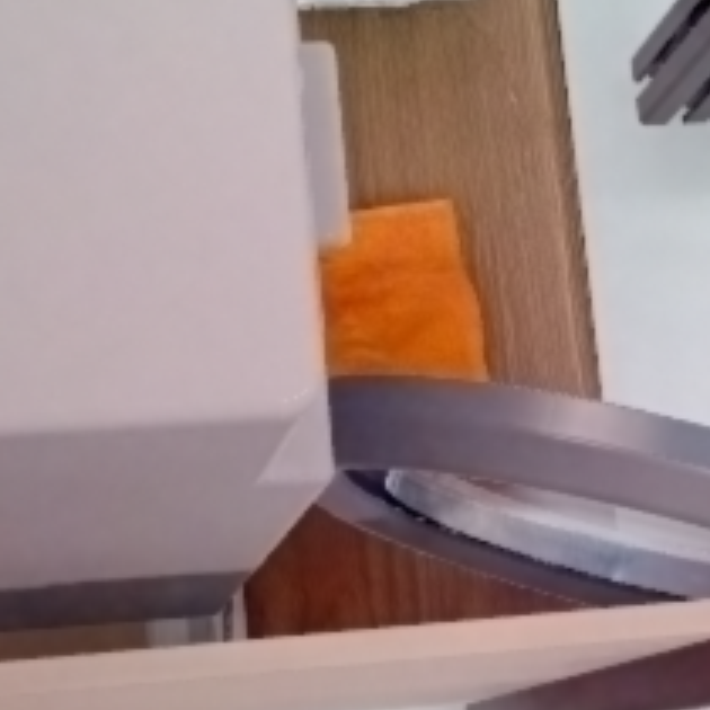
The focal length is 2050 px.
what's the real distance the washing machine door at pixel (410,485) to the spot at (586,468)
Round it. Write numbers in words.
sixteen centimetres

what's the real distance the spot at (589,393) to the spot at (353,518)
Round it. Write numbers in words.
twenty-one centimetres

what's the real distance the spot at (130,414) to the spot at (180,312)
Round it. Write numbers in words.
two centimetres

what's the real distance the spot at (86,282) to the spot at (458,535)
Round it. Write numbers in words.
thirty-nine centimetres

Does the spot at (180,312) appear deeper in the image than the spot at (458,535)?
no

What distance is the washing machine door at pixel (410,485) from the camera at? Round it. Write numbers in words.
seventy-three centimetres

